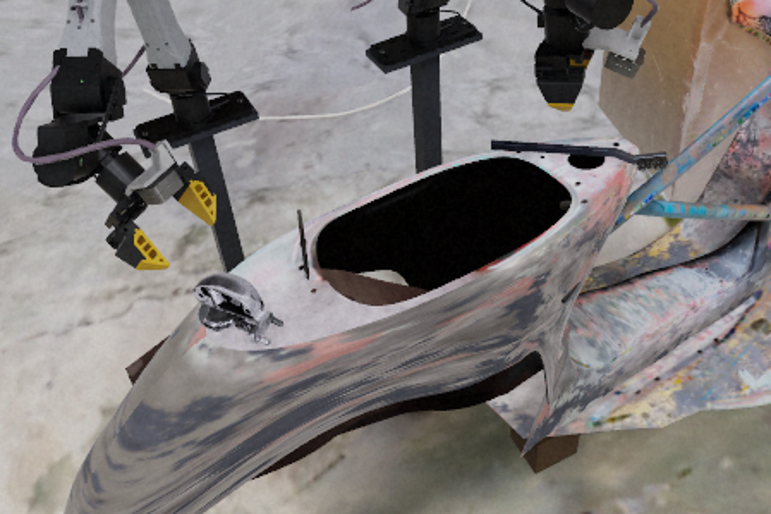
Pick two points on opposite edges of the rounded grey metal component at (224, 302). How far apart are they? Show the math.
Real span ≈ 13.0 cm
Edge pixels: (192, 292), (283, 321)
Span in pixels = √((283 − 192)² + (321 − 292)²) = 96 px
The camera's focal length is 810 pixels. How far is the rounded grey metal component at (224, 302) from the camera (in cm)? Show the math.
Distance from the camera = focal length × real span ÷ span in pixels = 810 × 13.0 ÷ 96 = 109.7 cm
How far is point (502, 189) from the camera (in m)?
1.310
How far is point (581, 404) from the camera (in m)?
1.394
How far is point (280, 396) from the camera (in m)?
1.017
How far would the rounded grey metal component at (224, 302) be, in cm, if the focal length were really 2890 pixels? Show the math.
Distance from the camera = focal length × real span ÷ span in pixels = 2890 × 13.0 ÷ 96 = 391.4 cm
